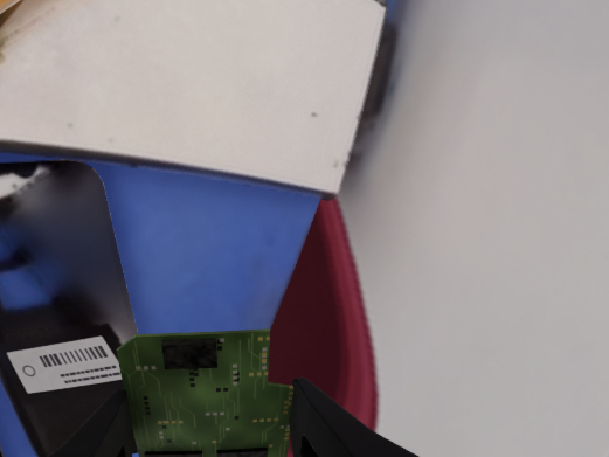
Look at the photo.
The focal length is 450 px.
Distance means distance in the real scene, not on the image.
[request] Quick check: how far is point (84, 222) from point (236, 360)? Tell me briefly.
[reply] The distance is about 7 cm.
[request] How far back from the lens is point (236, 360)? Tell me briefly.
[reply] Around 10 cm.
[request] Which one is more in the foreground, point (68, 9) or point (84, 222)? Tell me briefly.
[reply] That would be point (68, 9).
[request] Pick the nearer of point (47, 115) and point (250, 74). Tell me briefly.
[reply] Point (47, 115) sits closer.
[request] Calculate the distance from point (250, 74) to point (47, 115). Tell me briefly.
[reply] Approximately 6 cm.
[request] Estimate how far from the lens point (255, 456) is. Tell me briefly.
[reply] The depth is 11 cm.
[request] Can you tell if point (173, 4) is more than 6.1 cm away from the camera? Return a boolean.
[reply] true
